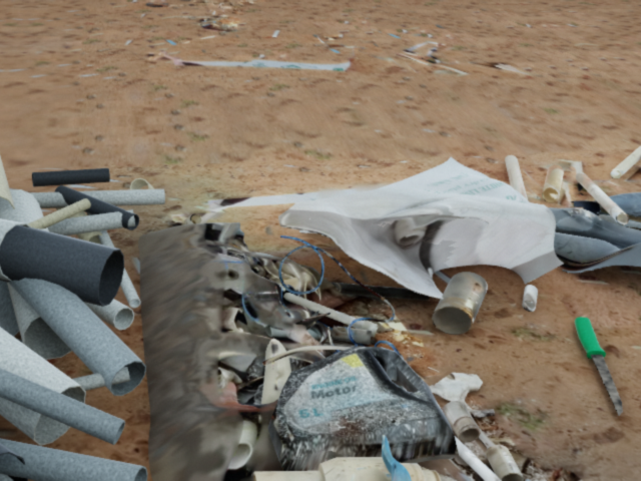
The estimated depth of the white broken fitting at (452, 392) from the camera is 1.34 m.
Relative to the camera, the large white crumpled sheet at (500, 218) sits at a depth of 1.50 m.
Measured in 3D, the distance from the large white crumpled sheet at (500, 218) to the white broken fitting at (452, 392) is 0.33 m.
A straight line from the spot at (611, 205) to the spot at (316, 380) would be 0.94 m long.
